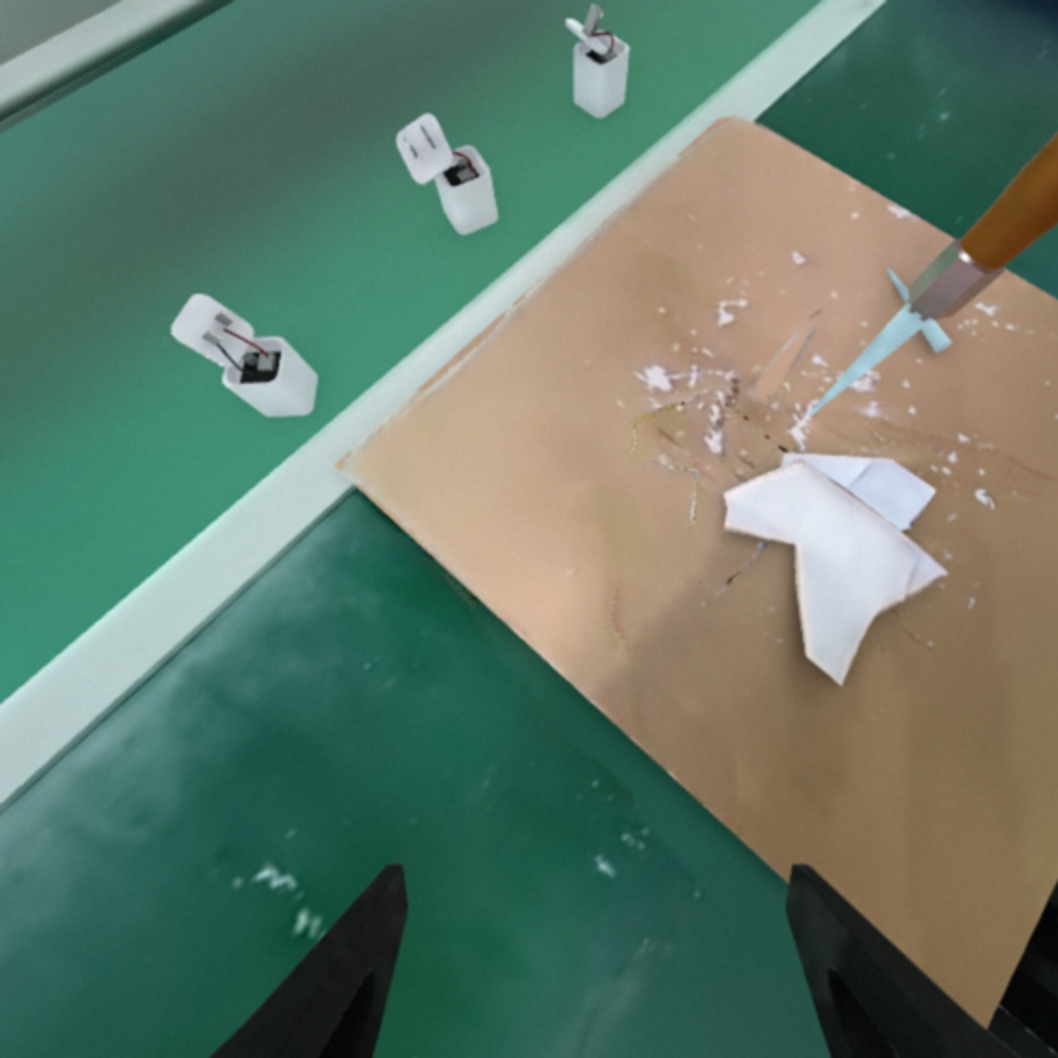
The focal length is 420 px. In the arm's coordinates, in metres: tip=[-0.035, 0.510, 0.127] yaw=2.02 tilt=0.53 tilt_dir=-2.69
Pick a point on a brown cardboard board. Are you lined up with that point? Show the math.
Brown cardboard board: pixel (886, 796)
Spot straight below the gripper: (583, 752)
Error right in the picture: about 0.139 m
Error up in the picture: about -0.017 m
Picture right, in the arm's axes = (cos(yaw), sin(yaw)) = (cos(2.02), sin(2.02)) = (-0.434, 0.901)
Picture up, in the arm's axes = (-sin(yaw), cos(yaw)) = (-0.901, -0.434)
Move = error right * picture right + error up * picture up = 0.139 * (-0.434, 0.901) + (-0.017) * (-0.901, -0.434) = (-0.045, 0.133) m
Target = tip + move = (-0.035, 0.510) + (-0.045, 0.133) = (-0.080, 0.643) m
Distance to move = sqrt((-0.045)^2 + 0.133^2) = 0.140 m
Lined up (within 0.02 m)? 0.140 >= 0.02, so no
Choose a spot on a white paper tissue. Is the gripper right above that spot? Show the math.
White paper tissue: pixel (842, 590)
Spot straight below the gripper: (583, 752)
Error right in the picture: about 0.132 m
Error up in the picture: about 0.077 m
Picture right, in the arm's axes = (cos(yaw), sin(yaw)) = (cos(2.02), sin(2.02)) = (-0.434, 0.901)
Picture up, in the arm's axes = (-sin(yaw), cos(yaw)) = (-0.901, -0.434)
Move = error right * picture right + error up * picture up = 0.132 * (-0.434, 0.901) + 0.077 * (-0.901, -0.434) = (-0.127, 0.086) m
Target = tip + move = (-0.035, 0.510) + (-0.127, 0.086) = (-0.162, 0.596) m
Distance to move = sqrt((-0.127)^2 + 0.086^2) = 0.153 m
Lined up (within 0.02 m)? 0.153 >= 0.02, so no
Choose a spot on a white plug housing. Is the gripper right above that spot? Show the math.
White plug housing: pixel (261, 384)
Spot straight below the gripper: (583, 752)
Error right in the picture: about -0.173 m
Error up in the picture: about 0.185 m
Picture right, in the arm's axes = (cos(yaw), sin(yaw)) = (cos(2.02), sin(2.02)) = (-0.434, 0.901)
Picture up, in the arm's axes = (-sin(yaw), cos(yaw)) = (-0.901, -0.434)
Move = error right * picture right + error up * picture up = -0.173 * (-0.434, 0.901) + 0.185 * (-0.901, -0.434) = (-0.092, -0.236) m
Target = tip + move = (-0.035, 0.510) + (-0.092, -0.236) = (-0.127, 0.274) m
Distance to move = sqrt((-0.092)^2 + (-0.236)^2) = 0.253 m
Lined up (within 0.02 m)? 0.253 >= 0.02, so no
